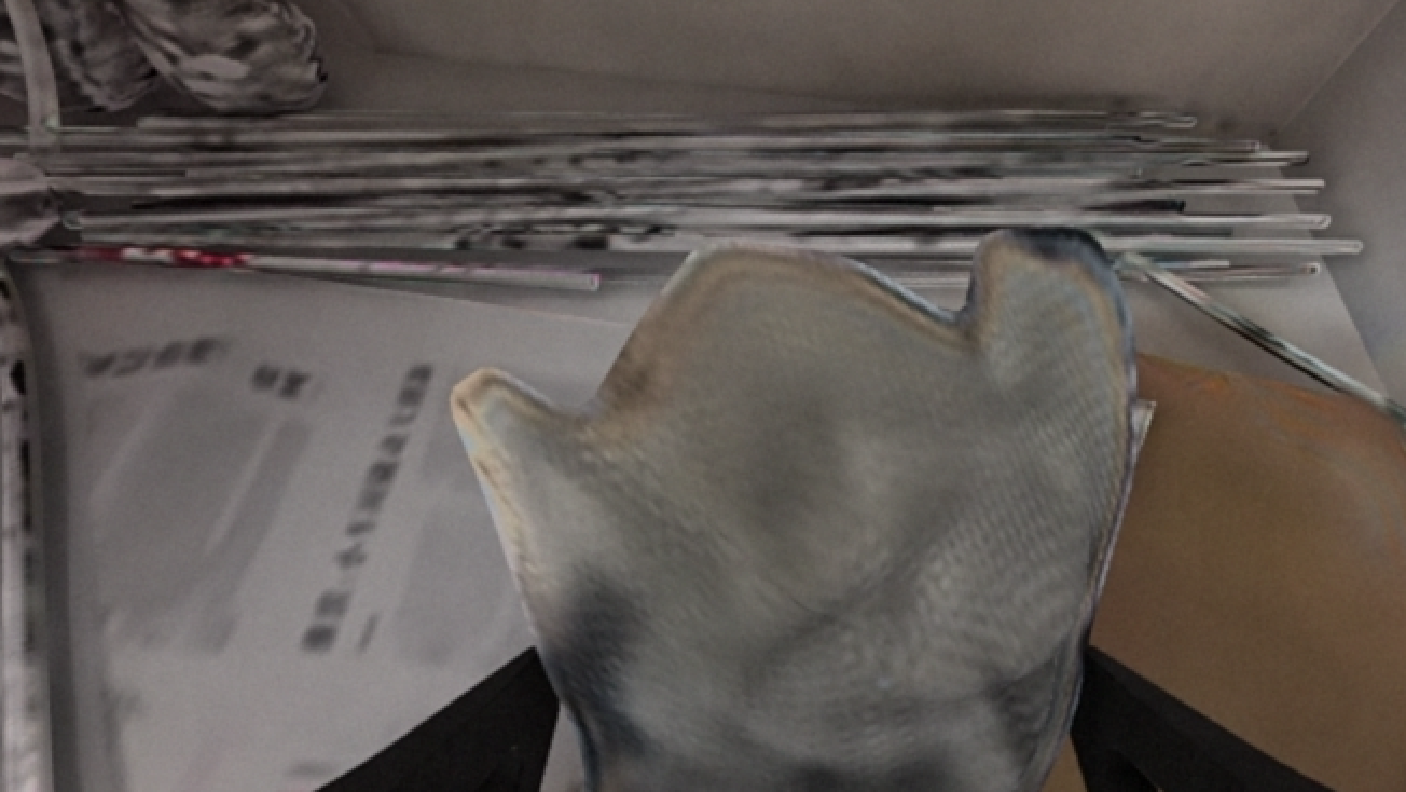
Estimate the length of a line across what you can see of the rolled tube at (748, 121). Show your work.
Actual size ≈ 48.9 cm
Opposite edges: (138, 127), (1196, 117)
Apparent size = √((1196 − 138)² + (127 − 117)²) = 1058 px
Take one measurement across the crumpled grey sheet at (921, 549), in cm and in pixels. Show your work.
Actual size ≈ 9.7 cm
Opposite edges: (539, 651), (1127, 495)
Apparent size = √((1127 − 539)² + (651 − 495)²) = 608 px
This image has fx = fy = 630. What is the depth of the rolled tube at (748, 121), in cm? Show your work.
Distance from the camera = focal length × actual size / apparent size = 630 × 48.9 / 1058 = 29.1 cm
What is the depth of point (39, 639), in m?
0.180
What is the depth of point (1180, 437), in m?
0.234
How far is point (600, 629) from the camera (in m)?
0.094
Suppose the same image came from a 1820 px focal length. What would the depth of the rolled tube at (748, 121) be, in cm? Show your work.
Distance from the camera = focal length × actual size / apparent size = 1820 × 48.9 / 1058 = 84.1 cm
